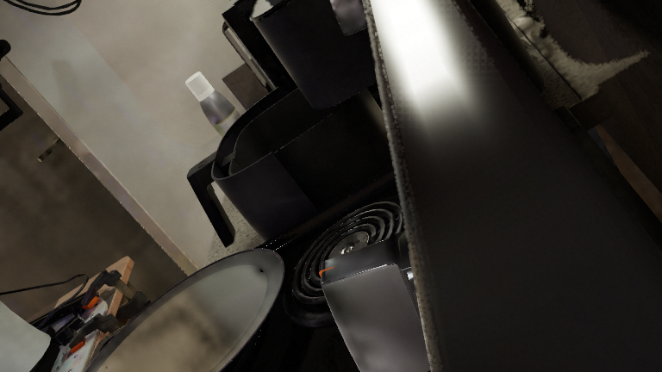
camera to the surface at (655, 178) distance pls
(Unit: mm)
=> 665 mm
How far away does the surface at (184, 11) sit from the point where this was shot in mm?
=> 1686 mm
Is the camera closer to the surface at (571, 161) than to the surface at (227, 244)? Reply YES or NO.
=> YES
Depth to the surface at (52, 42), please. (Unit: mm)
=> 1714 mm
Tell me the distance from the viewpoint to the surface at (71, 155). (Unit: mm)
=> 2709 mm
